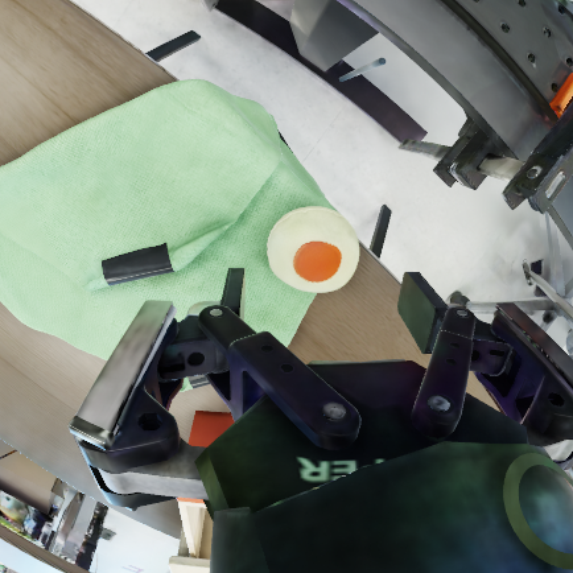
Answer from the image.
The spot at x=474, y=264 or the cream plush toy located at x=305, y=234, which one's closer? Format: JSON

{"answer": "cream plush toy located at x=305, y=234"}

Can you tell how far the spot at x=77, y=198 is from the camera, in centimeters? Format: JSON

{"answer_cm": 21.2}

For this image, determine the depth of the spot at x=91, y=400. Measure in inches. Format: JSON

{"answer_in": 2.9}

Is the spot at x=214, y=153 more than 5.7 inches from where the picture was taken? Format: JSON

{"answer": true}

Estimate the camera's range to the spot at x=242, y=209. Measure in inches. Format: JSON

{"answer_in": 8.7}

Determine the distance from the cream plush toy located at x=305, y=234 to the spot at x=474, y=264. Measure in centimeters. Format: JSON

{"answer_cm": 102.9}

